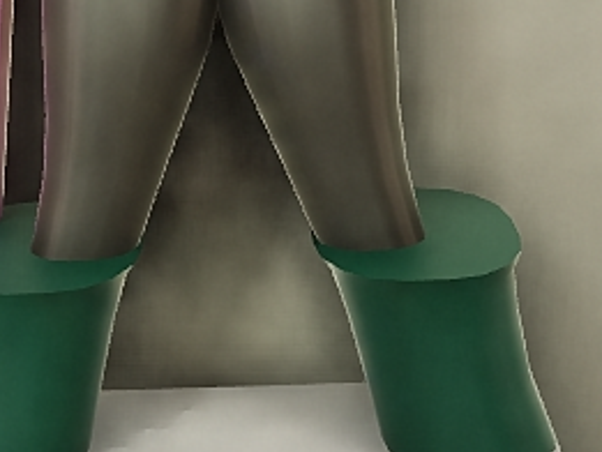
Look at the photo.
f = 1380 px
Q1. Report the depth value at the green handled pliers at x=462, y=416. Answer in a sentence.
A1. As far as I can tell, the green handled pliers at x=462, y=416 are 80 millimeters from the camera.

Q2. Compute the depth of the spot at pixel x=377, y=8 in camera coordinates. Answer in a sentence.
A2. The spot at pixel x=377, y=8 has a depth from the camera of 73 millimeters.

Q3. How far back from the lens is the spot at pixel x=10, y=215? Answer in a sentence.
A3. The distance from the camera to the spot at pixel x=10, y=215 is 85 millimeters.

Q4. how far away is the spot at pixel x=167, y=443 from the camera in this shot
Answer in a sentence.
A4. Relative to the camera, the spot at pixel x=167, y=443 sits at a depth of 85 millimeters.

